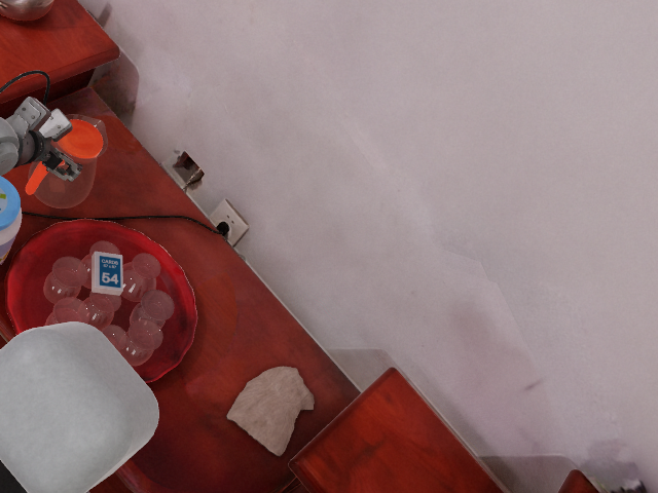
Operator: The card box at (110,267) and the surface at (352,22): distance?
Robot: 0.64 metres
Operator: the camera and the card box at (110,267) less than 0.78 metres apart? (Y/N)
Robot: N
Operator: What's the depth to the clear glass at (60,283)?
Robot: 1.62 metres
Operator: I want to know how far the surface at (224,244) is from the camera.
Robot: 1.96 metres
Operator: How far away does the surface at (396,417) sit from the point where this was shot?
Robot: 1.77 metres
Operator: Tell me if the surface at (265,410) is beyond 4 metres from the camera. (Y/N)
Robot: N
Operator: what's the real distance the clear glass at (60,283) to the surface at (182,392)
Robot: 0.31 metres
